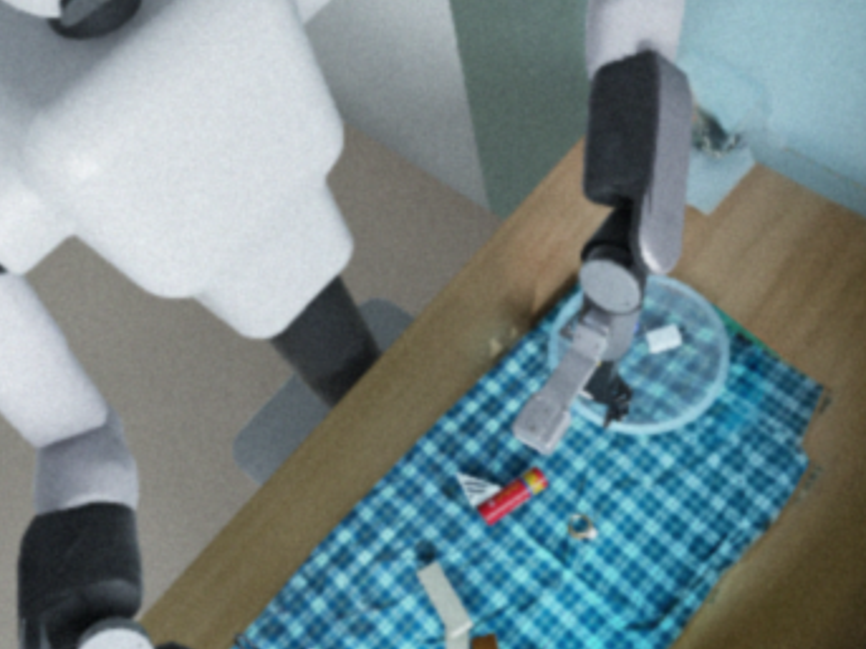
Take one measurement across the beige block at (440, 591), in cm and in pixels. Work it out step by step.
Actual span ≈ 8.8 cm
Edge pixels: (426, 567), (462, 630)
Span in pixels = √((462 − 426)² + (630 − 567)²) = 73 px
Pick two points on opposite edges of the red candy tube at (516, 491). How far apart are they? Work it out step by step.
Actual span ≈ 8.8 cm
Edge pixels: (482, 516), (542, 474)
Span in pixels = √((542 − 482)² + (516 − 474)²) = 73 px
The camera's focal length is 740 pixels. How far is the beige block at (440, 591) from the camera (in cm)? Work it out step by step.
Distance = focal length × actual span / span in pixels = 740 × 8.8 / 73 = 89.2 cm
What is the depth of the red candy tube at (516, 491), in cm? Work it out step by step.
Distance = focal length × actual span / span in pixels = 740 × 8.8 / 73 = 89.2 cm
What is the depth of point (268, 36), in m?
0.593
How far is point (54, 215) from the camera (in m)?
0.574
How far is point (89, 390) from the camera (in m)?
0.759
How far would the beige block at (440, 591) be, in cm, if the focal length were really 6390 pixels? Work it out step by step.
Distance = focal length × actual span / span in pixels = 6390 × 8.8 / 73 = 770.3 cm
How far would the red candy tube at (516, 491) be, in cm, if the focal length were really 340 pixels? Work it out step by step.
Distance = focal length × actual span / span in pixels = 340 × 8.8 / 73 = 41.0 cm
